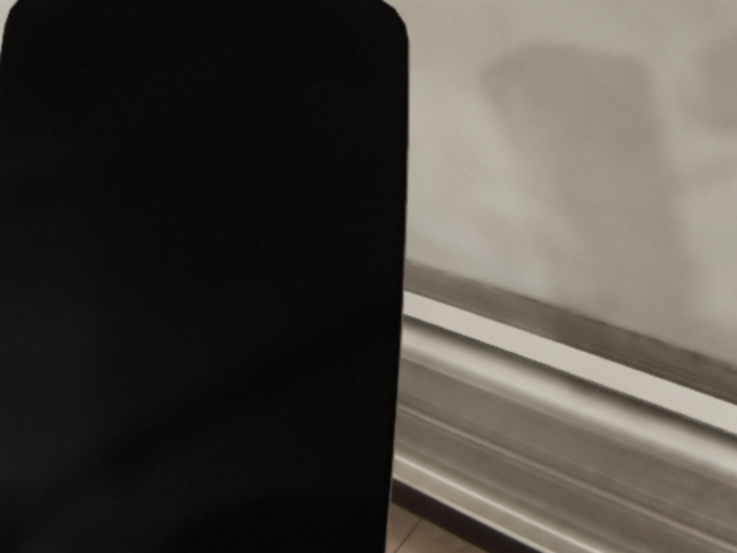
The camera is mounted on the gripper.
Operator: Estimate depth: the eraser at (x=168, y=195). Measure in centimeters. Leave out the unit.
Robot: 7.6
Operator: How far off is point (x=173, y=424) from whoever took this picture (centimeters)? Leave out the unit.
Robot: 7.5
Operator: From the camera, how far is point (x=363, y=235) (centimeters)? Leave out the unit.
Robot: 7.9
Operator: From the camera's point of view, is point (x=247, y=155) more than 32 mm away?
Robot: yes
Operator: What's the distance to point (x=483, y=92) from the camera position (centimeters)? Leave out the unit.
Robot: 22.4
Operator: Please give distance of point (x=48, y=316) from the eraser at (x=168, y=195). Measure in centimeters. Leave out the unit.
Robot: 1.9
